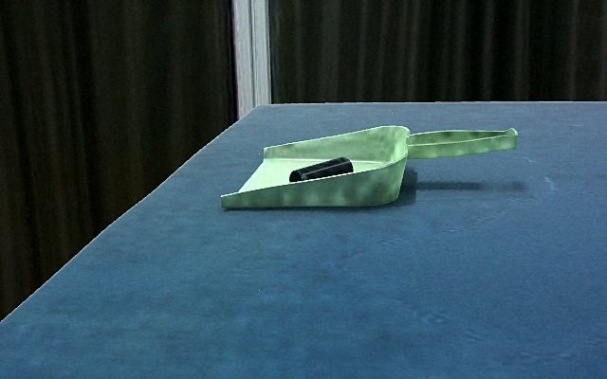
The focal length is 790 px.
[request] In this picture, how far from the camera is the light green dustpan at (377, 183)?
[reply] 0.466 metres.
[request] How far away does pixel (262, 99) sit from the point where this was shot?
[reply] 1.055 metres.
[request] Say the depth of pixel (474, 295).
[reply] 0.347 metres.
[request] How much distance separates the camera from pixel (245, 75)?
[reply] 1.034 metres.
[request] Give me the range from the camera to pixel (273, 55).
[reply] 1.051 metres.
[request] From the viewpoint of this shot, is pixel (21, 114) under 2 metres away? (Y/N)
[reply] Y.
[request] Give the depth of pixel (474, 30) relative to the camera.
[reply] 1.005 metres.
